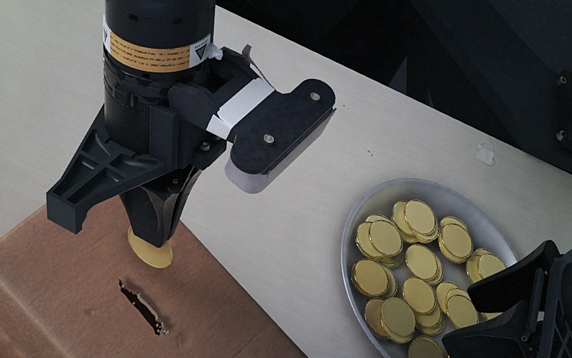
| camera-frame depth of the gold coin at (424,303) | 40.0 in |
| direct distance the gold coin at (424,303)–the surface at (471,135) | 8.3 in |
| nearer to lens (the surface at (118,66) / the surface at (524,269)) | the surface at (118,66) |
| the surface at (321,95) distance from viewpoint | 25.7 in |
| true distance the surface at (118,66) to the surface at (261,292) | 14.2 in |
